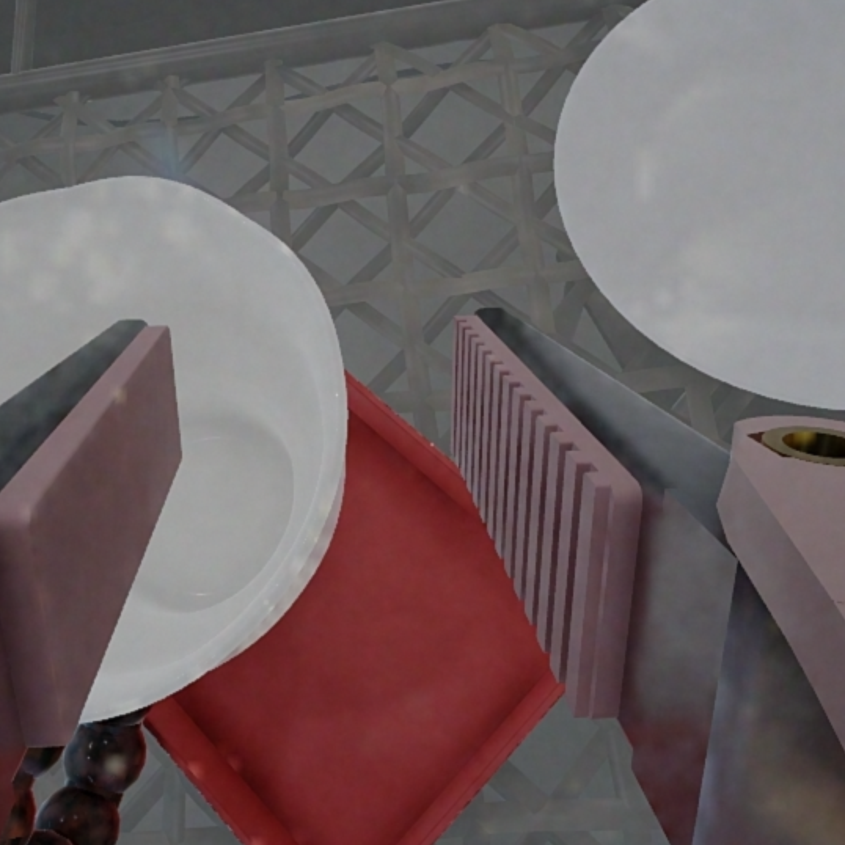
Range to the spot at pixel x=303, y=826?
20.6 cm.
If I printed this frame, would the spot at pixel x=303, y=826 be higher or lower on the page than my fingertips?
Lower.
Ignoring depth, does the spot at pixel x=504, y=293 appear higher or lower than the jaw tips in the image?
Higher.
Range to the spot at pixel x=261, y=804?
20.7 cm.
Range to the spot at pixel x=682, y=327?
22.1 cm.
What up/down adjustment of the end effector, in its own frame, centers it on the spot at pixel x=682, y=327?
Down by 1.7 cm.
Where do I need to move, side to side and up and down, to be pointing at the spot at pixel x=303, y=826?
Left by 0.4 cm, down by 13.7 cm.
